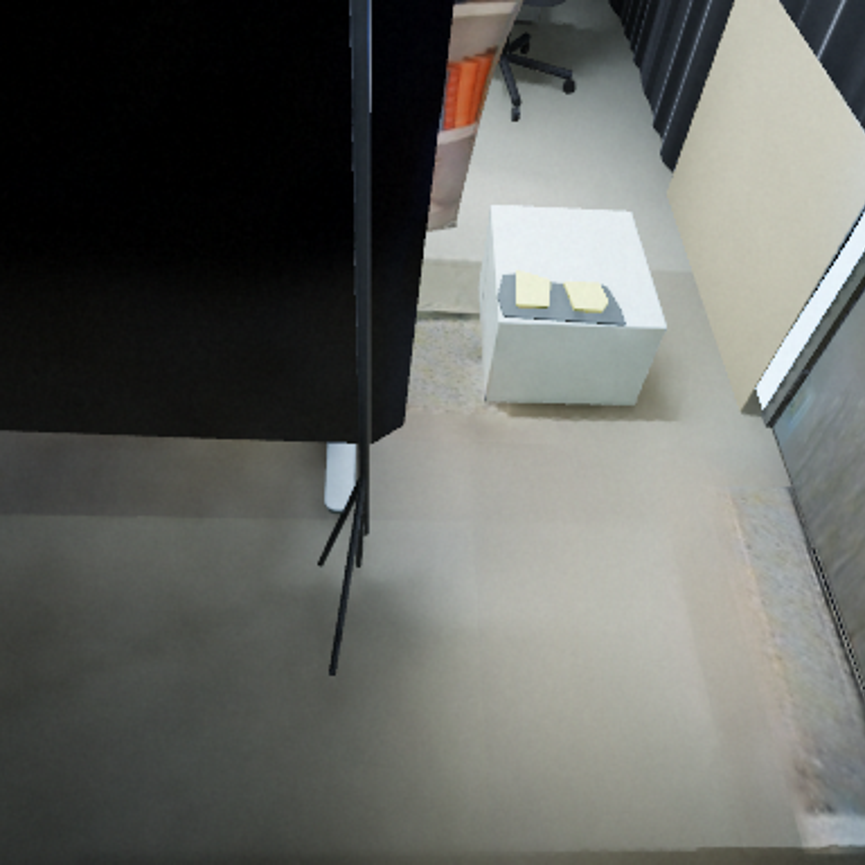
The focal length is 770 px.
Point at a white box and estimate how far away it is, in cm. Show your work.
Location: (580, 239)
Endpoints: (570, 403), (575, 209)
Size in the image = sqrt((575 - 570)^2 + (403 - 209)^2) = 194 px
Actual size: about 57.7 cm
Depth = focal length * actual size / size in the image = 770 * 57.7 / 194 = 229.0 cm
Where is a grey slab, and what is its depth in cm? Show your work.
Location: (546, 302)
Endpoints: (498, 293), (617, 301)
Size in the image = sqrt((617 - 498)^2 + (301 - 293)^2) = 119 px
Actual size: about 31.9 cm
Depth = focal length * actual size / size in the image = 770 * 31.9 / 119 = 206.4 cm
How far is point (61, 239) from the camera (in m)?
1.174
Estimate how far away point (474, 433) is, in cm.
212.5
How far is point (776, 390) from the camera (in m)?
2.192
